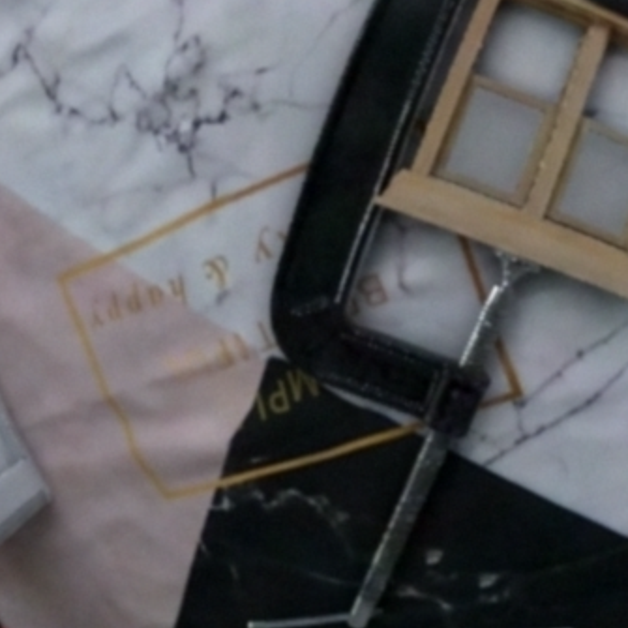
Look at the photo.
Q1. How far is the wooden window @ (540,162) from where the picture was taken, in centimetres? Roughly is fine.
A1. approx. 28 cm

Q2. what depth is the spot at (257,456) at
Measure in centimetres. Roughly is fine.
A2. approx. 37 cm

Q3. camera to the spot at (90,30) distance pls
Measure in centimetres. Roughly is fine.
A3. approx. 33 cm

